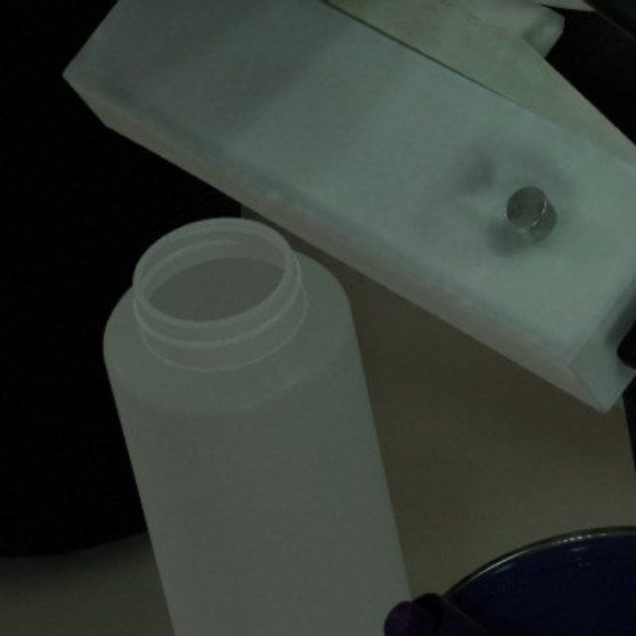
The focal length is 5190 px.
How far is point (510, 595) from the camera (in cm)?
113.8
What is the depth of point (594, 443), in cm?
128.6
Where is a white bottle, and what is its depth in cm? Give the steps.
Position in the image: (304, 586)
Endpoints: (160, 576), (393, 518)
Size in the image = √((393 - 160)² + (576 - 518)²) = 240 px
Physical size ≈ 5.2 cm
Distance = focal length × physical size / size in the image = 5190 × 5.2 / 240 = 112.5 cm
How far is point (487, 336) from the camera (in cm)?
92.0
